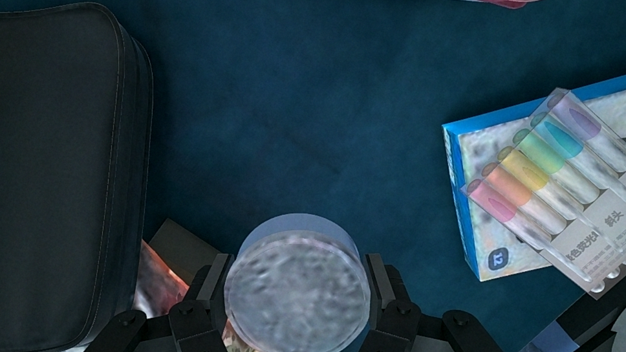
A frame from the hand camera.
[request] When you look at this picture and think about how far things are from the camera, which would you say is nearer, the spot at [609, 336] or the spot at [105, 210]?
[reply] the spot at [105, 210]
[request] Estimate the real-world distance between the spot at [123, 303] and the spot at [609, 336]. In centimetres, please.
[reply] about 40.2 cm
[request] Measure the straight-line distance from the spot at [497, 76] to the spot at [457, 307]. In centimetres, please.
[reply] about 19.8 cm
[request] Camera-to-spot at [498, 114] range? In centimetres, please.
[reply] about 30.9 cm
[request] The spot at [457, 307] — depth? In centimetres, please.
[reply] about 37.6 cm
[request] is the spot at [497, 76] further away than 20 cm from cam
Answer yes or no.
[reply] yes
